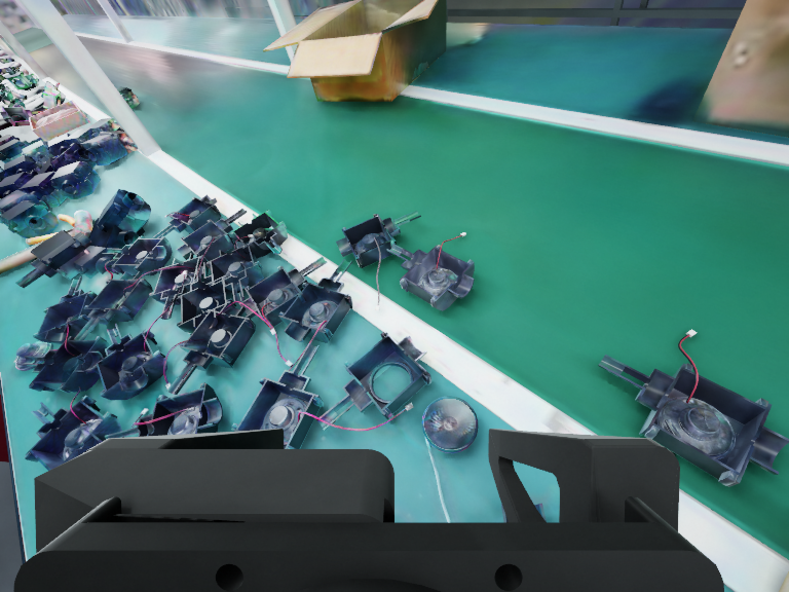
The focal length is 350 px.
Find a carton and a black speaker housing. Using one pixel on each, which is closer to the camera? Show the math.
Carton: pixel (345, 41), depth ≈ 70.4 cm
Black speaker housing: pixel (436, 274), depth ≈ 40.5 cm
Compare the depths: 40.5 < 70.4
Closer: black speaker housing
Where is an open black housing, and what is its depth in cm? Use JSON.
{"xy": [283, 411], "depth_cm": 33.6}
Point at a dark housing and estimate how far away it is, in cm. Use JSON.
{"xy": [308, 316], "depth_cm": 42.0}
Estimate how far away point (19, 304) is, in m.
0.59
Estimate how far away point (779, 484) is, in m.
0.25
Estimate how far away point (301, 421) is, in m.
0.32
